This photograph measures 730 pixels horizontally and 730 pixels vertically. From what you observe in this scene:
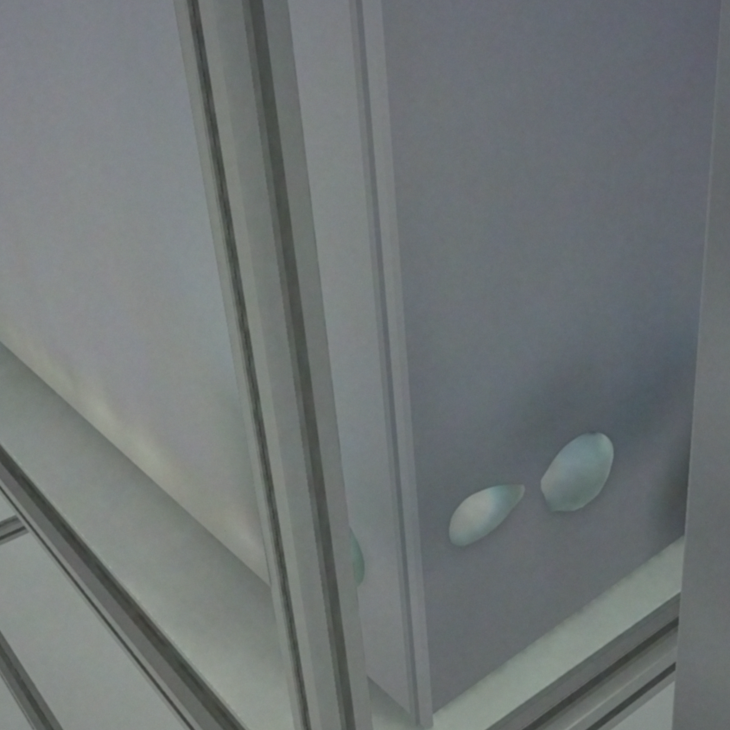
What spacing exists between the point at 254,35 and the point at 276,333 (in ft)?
0.36

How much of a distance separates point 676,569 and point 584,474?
0.16 m

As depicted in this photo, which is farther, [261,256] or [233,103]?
[261,256]

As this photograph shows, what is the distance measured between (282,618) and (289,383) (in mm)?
134

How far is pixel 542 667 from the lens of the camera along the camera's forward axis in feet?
2.24

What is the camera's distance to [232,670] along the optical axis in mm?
703

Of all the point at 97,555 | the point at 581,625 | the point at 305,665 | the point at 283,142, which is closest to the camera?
the point at 283,142

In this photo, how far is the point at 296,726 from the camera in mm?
516

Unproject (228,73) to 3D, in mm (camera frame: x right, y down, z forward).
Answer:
(-46, -99, 343)

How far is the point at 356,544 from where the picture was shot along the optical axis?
0.63m

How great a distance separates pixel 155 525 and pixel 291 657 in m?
0.39

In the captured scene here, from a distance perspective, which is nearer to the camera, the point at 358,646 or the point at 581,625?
the point at 358,646

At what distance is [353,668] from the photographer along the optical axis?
48.8 centimetres

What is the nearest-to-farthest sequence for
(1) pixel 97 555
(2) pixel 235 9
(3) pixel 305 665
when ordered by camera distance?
(2) pixel 235 9 → (3) pixel 305 665 → (1) pixel 97 555

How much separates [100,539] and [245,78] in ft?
1.91

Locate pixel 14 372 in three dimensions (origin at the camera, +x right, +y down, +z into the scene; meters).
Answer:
(-0.391, 0.009, 1.131)

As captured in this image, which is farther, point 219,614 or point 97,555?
point 97,555

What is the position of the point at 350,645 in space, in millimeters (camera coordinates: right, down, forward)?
(-7, 132, 481)

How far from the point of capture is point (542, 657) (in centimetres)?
69.0

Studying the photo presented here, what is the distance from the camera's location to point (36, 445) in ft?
3.24

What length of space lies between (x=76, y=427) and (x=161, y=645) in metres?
0.32

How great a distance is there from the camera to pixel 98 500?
0.90 metres

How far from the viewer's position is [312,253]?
39.1 centimetres
